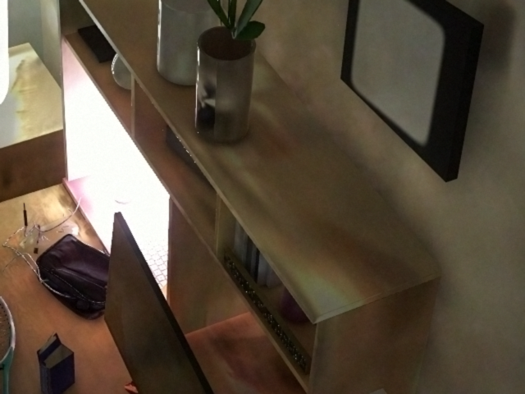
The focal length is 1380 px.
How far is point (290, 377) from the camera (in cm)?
320.5
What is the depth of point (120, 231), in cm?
287.2
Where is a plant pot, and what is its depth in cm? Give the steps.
Location: (222, 81)
Edge pixels: (196, 64), (253, 74)
Apparent size = sqrt((253 - 196)**2 + (74 - 64)**2) = 58 px
Actual size ~ 10.8 cm
Depth = focal length * actual size / apparent size = 1380 * 10.8 / 58 = 257.0 cm
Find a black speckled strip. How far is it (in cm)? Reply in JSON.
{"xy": [301, 360], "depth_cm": 259.6}
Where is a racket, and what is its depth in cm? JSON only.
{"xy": [5, 363], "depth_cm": 315.0}
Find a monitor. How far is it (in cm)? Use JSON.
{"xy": [148, 351], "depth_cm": 284.4}
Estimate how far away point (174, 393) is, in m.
2.739
